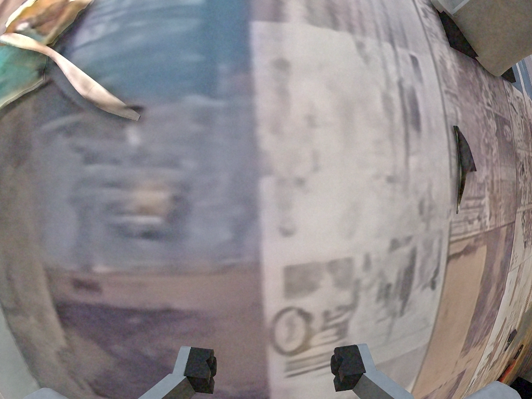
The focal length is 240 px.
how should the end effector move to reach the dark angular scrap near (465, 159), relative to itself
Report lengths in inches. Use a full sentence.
Along the gripper's own axes, the dark angular scrap near (465, 159) is offset from the fingertips by 7.2 inches right, 3.0 inches up and 4.2 inches forward.
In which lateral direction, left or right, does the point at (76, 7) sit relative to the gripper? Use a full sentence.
To center on the point at (76, 7), the arm must translate left.
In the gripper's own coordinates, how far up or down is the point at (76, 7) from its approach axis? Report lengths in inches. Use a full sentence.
On the wrist cam picture, the point at (76, 7) is away from where the fingers aim, vertically, by 8.3 inches up.
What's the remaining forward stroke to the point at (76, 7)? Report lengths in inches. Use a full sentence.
The approach depth from the fingertips to the point at (76, 7) is about 3.6 inches.
